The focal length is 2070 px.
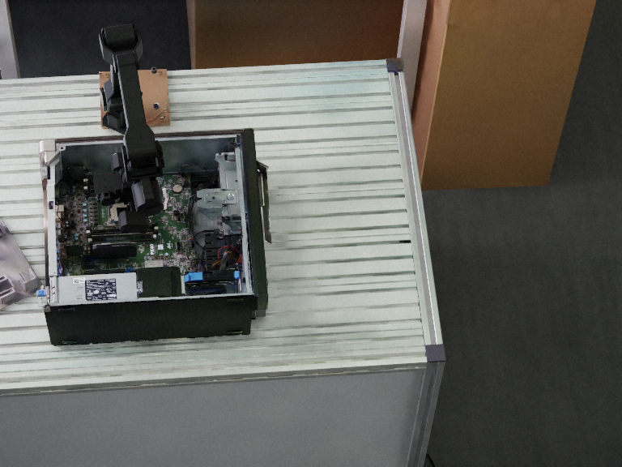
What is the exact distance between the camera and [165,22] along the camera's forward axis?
19.308 ft

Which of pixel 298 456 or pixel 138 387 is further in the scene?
pixel 298 456

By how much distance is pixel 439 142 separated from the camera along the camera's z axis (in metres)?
5.446

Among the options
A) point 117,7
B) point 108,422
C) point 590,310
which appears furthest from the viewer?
point 117,7

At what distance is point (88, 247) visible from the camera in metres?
4.427

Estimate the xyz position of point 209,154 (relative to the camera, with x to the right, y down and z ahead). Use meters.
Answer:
(-0.224, -0.174, 4.557)

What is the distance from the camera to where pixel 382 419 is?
467.0 centimetres

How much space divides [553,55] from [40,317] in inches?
60.09

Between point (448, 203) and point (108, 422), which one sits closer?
point (108, 422)

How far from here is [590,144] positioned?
576.0 cm

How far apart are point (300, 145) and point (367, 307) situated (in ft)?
1.442

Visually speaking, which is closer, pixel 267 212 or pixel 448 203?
pixel 267 212

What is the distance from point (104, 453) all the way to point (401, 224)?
0.849 m

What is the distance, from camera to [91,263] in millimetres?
4468

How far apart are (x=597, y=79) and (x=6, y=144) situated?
194.9cm

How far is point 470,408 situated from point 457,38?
956mm

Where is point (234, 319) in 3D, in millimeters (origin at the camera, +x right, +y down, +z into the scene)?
(-161, 182, 4361)

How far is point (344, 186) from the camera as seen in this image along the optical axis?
4640mm

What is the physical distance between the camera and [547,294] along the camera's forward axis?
18.026ft

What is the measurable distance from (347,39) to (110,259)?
1289 millimetres

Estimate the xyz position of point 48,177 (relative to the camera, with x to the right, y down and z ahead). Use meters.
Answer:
(-0.563, -0.119, 4.440)

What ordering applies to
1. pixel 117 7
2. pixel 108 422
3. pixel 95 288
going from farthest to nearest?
pixel 117 7 > pixel 108 422 > pixel 95 288

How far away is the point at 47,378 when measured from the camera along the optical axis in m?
4.366
